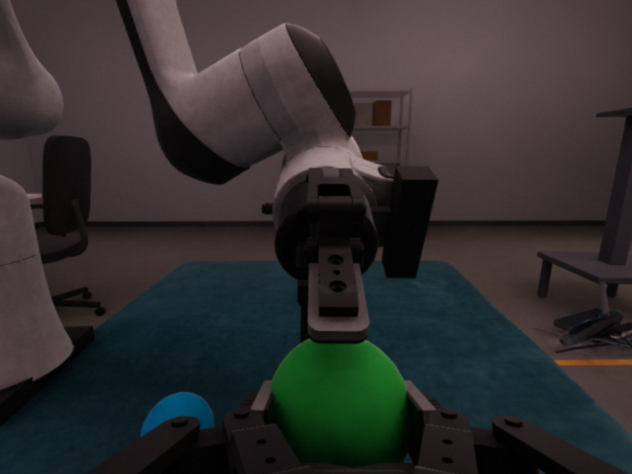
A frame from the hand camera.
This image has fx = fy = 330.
Query: depth of the surface at (345, 454)
Result: About 0.115 m.
Query: Camera-wise, the surface at (193, 161) or the surface at (32, 275), which is closer?
Result: The surface at (193, 161).
Query: What depth does the camera see the surface at (147, 395) at?
Result: About 0.393 m.
Query: What's the camera's distance to the surface at (210, 156)?
Result: About 0.300 m.
